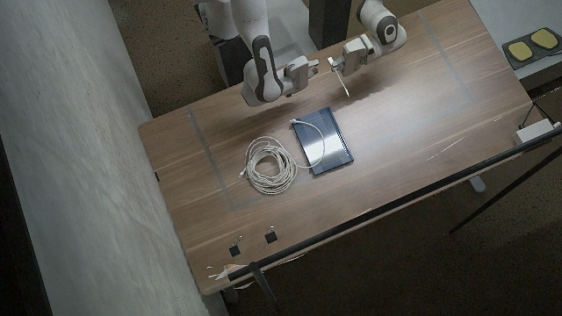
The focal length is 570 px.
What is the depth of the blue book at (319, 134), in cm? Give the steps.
Actual size ≈ 24.2 cm
Endpoints: (310, 113), (334, 168)
Size in pixels = √((334 - 310)² + (168 - 113)²) = 60 px
Distance = focal length × actual size / size in pixels = 570 × 24.2 / 60 = 229.9 cm
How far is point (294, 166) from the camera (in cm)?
219.0
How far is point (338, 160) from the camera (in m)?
2.169
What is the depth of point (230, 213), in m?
2.140
